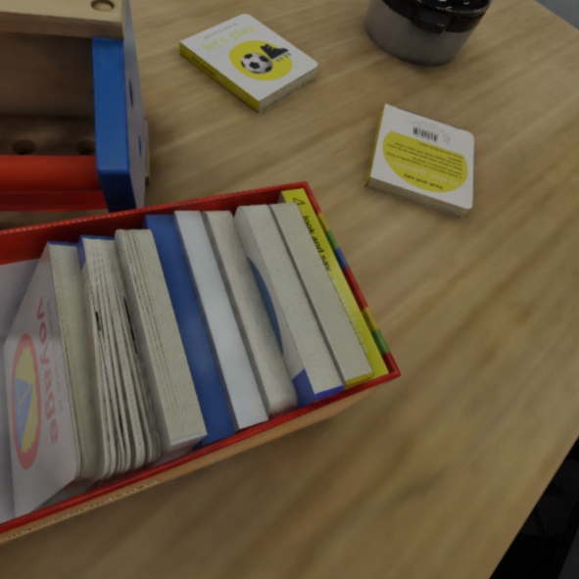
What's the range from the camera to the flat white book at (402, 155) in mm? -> 348 mm
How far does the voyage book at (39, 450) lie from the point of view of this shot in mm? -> 157 mm
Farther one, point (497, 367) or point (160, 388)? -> point (497, 367)
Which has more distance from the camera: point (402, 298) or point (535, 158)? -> point (535, 158)
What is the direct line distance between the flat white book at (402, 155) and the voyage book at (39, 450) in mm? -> 329 mm
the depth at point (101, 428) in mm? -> 128 mm
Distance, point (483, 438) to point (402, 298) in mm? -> 104 mm
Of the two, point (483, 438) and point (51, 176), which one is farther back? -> point (483, 438)
